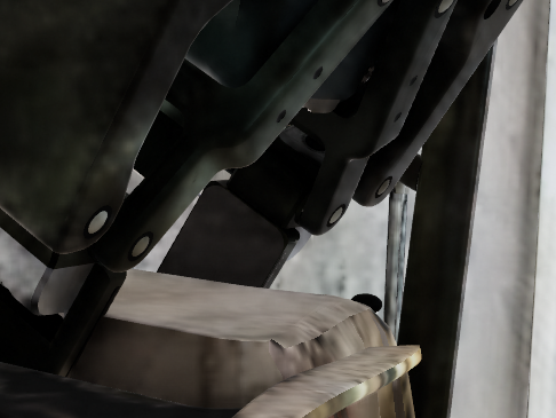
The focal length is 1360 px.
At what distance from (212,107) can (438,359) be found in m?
0.405

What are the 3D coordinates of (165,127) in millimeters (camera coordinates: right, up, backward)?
(-18, 13, -221)

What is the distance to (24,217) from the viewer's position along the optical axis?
0.618 ft

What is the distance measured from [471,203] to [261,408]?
44.7 centimetres

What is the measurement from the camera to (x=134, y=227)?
0.206 metres

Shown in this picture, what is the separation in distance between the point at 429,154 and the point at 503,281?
1.371m

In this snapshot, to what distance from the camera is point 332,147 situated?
0.867 feet

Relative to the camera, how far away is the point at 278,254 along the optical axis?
27.9cm

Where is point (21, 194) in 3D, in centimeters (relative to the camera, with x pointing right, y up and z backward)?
(-3.6, 0.2, -18.7)

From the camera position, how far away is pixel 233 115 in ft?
0.685

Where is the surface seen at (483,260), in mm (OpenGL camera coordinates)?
(289, -73, -1953)

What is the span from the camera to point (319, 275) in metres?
1.982

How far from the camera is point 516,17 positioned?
192.7cm

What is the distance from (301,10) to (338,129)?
52mm

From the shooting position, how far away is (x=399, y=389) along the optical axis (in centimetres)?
25.9

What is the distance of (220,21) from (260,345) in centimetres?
5.1

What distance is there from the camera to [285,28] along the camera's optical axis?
0.212 metres
